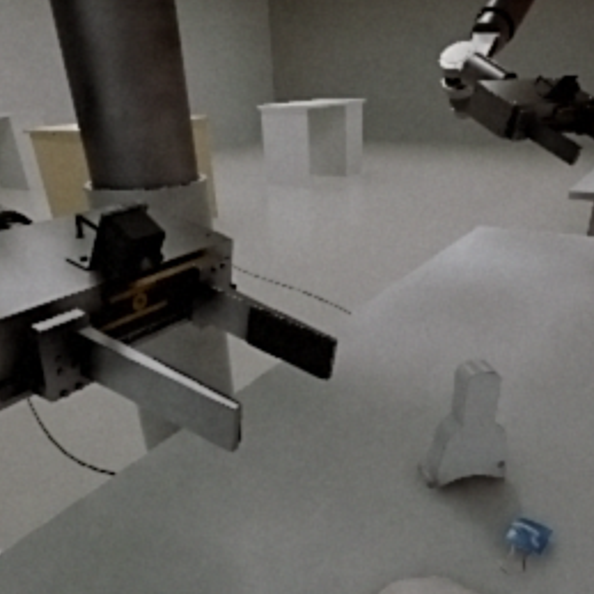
From the look of it, the light grey angular block at (x=462, y=443) is 36.0cm from the camera.
Relative to the camera, pixel (x=501, y=106) sits at a depth of 82.0cm.
Taking depth into account, pixel (x=83, y=301) and the light grey angular block at (x=462, y=443) are 24.6cm apart.
Pixel (x=83, y=301) lies at roughly 28.2cm from the camera.
